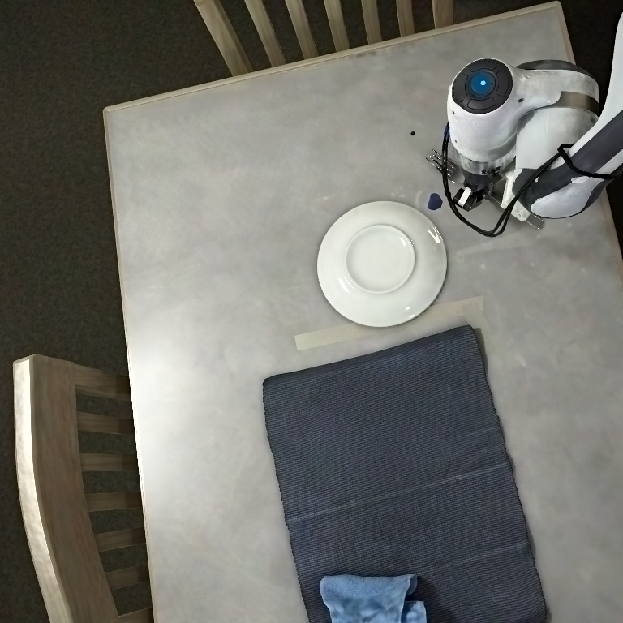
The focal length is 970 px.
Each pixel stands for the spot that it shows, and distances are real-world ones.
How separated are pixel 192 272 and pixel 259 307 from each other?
125 mm

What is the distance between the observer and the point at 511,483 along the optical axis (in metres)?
1.365

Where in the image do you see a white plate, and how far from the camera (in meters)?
(392,251), 1.452 meters

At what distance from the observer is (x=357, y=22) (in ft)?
7.915

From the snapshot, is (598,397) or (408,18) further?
(408,18)

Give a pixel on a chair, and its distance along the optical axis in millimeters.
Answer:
(55,428), 1433 millimeters

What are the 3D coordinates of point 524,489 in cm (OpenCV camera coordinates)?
(29.8, 25.0, 136.3)

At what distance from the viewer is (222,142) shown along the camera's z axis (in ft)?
5.158

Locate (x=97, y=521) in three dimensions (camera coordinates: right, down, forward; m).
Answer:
(-0.497, 0.488, 2.263)

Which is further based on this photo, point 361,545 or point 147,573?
point 147,573

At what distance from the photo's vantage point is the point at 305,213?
1517mm

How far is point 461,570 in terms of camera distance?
1.352m

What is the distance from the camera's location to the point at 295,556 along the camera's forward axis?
1398 millimetres

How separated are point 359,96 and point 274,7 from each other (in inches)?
40.70

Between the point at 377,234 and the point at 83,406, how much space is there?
1.137m

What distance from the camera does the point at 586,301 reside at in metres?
1.403

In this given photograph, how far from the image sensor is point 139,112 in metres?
1.614

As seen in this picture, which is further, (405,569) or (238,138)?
(238,138)

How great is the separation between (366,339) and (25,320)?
1.242 m
